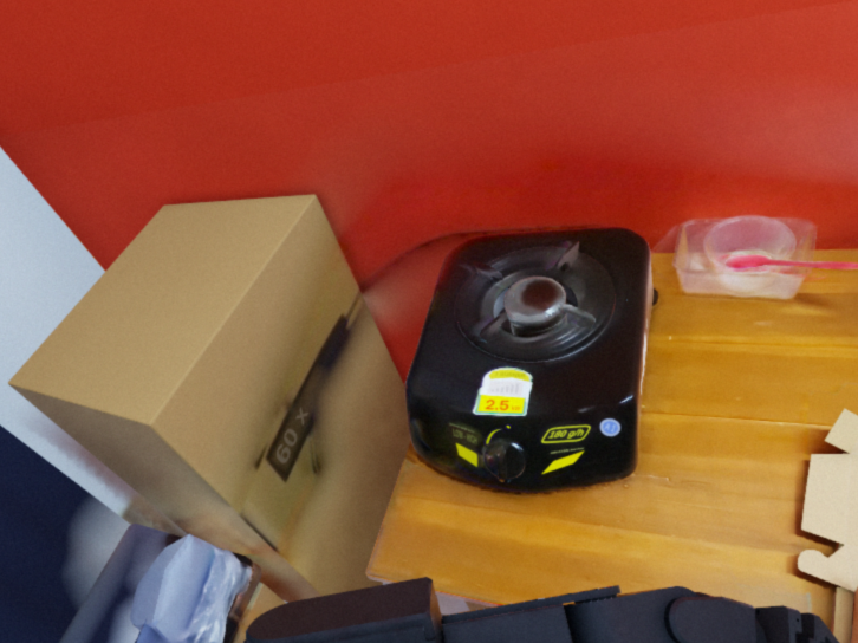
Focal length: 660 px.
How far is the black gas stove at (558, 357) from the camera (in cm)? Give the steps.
Physical span ≈ 30.5 cm
Edges: (418, 339), (645, 369)
Span in pixels = √((645 − 418)² + (369 − 339)²) = 229 px
Depth = focal length × physical span ÷ span in pixels = 660 × 30.5 ÷ 229 = 87.9 cm
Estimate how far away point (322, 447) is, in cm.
134.9
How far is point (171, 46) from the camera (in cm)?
104.3
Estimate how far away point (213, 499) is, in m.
1.16
